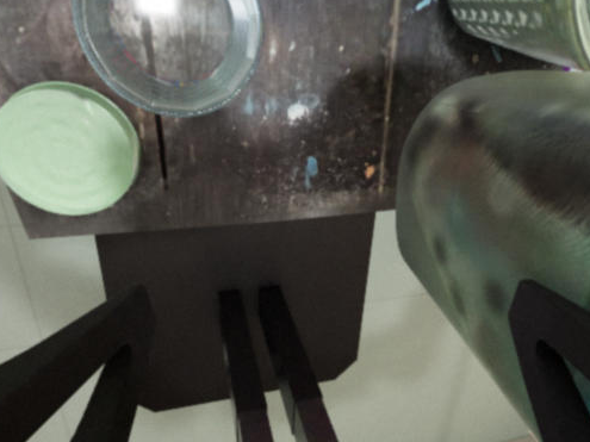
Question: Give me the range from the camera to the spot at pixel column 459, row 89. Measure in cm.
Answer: 17.1 cm or so.

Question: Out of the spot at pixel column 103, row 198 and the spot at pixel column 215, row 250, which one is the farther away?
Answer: Farther: the spot at pixel column 215, row 250

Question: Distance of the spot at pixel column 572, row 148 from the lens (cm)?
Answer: Estimated at 10.5 cm.

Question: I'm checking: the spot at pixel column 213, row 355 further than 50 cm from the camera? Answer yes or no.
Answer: Yes.

